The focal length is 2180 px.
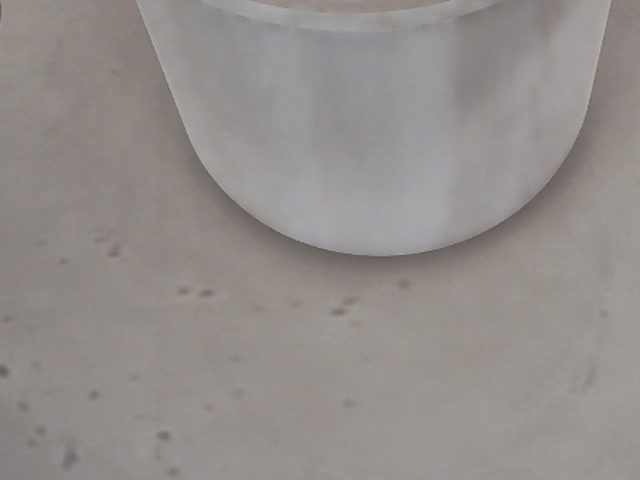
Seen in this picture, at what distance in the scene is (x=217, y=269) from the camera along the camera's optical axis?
944mm

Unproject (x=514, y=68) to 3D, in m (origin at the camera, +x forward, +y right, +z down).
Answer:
(0.802, 0.072, -0.063)

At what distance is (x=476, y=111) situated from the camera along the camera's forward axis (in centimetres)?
81.9

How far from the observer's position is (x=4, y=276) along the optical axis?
3.116 ft

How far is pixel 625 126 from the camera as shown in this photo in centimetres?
96.0

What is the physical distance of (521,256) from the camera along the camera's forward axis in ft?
3.074

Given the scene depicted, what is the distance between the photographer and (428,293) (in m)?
0.933

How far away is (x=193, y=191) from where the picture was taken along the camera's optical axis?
0.961 metres

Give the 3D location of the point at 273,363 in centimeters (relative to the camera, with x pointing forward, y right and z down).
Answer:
(92.4, -1.9, 5.2)

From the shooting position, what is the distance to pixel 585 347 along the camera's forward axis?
0.917 metres

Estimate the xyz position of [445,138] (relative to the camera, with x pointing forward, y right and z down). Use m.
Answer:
(0.832, 0.048, -0.039)

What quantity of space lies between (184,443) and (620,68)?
25.7cm

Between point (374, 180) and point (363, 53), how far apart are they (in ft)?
0.366

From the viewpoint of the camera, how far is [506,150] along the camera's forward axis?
869 mm
